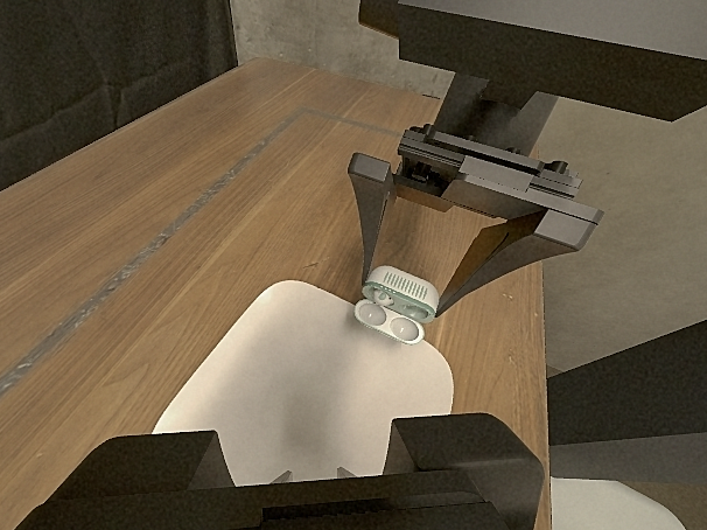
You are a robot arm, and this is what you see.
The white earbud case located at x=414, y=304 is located 0.131 meters from the end effector's fingertips.
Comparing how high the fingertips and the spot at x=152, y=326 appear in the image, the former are lower.
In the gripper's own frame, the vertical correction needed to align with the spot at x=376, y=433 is 0.054 meters down.
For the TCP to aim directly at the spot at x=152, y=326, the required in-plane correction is 0.167 meters to the left and 0.014 meters up.
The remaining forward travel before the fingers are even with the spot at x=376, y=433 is 0.081 meters.
